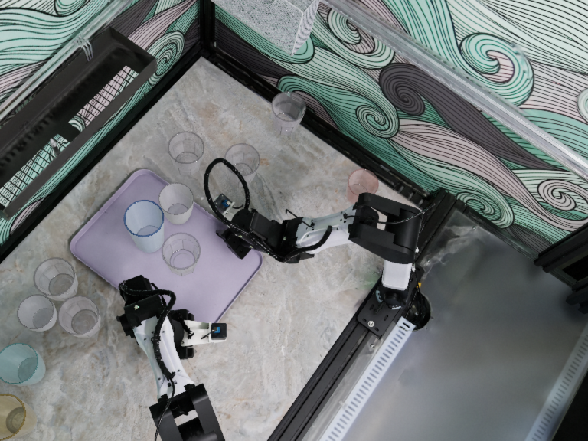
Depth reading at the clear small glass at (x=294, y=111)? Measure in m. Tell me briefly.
I'd estimate 1.63 meters.
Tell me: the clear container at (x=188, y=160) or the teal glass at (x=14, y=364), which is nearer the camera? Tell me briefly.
Looks like the teal glass.
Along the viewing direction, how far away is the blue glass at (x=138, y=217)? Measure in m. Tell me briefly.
It's 1.45 meters away.
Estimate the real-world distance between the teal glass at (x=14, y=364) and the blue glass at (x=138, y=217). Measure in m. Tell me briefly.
My estimate is 0.40 meters.
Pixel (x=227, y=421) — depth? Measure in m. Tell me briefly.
About 1.39 meters.
